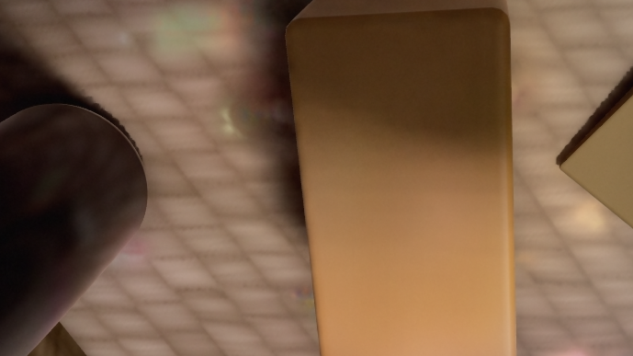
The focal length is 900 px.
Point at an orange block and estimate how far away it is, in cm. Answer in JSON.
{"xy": [426, 302], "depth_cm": 15.4}
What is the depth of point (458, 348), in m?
0.156
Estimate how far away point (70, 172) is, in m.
0.166
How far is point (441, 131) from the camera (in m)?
0.142
